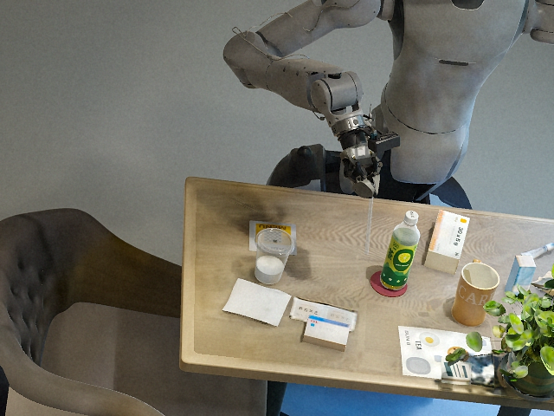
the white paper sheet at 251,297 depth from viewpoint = 4.3 m
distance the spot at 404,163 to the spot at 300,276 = 0.5 m
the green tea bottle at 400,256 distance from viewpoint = 4.3 m
